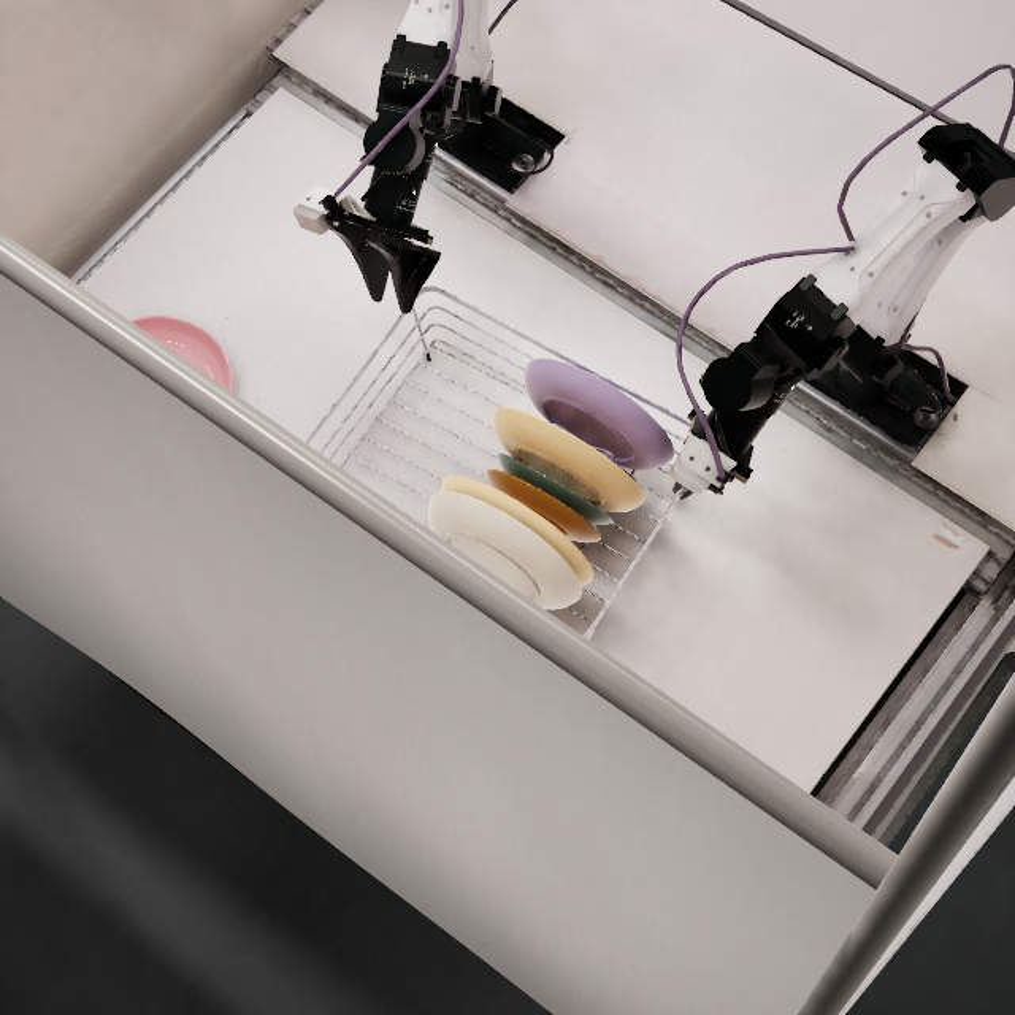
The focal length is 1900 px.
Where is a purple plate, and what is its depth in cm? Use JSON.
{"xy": [586, 403], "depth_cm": 209.7}
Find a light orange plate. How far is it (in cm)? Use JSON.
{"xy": [524, 514], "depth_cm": 201.8}
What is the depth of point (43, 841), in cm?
287.6
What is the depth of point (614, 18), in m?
2.553
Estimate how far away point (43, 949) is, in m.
2.806
